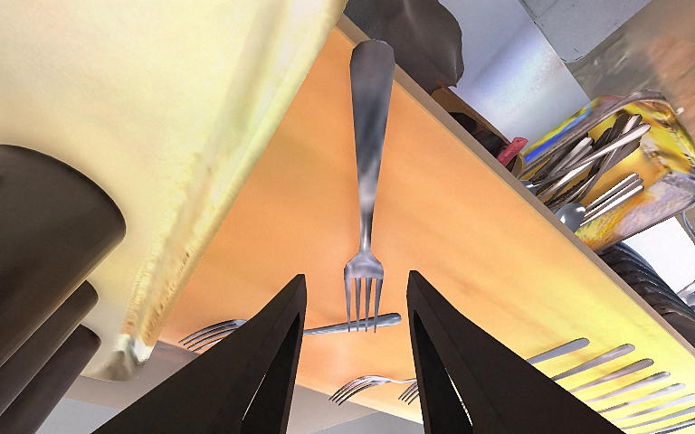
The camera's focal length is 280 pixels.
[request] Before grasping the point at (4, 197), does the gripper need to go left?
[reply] yes
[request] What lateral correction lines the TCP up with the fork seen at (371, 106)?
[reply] Close to 5 millimeters to the right.
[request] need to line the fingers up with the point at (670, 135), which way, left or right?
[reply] I'd say right.
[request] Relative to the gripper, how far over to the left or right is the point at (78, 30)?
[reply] 99 millimeters to the left, roughly.
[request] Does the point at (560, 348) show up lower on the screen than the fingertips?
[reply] Yes.
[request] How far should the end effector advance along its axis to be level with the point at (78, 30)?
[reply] 30 millimeters more.
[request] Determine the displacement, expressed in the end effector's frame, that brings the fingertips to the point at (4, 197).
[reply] It's 140 millimeters to the left, 32 millimeters up and 10 millimeters forward.
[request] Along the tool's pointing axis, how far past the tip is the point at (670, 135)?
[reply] Close to 239 millimeters.
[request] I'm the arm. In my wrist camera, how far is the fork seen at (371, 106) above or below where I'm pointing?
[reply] Jog 63 millimeters up.
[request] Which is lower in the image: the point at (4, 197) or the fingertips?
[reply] The fingertips are lower in the image.
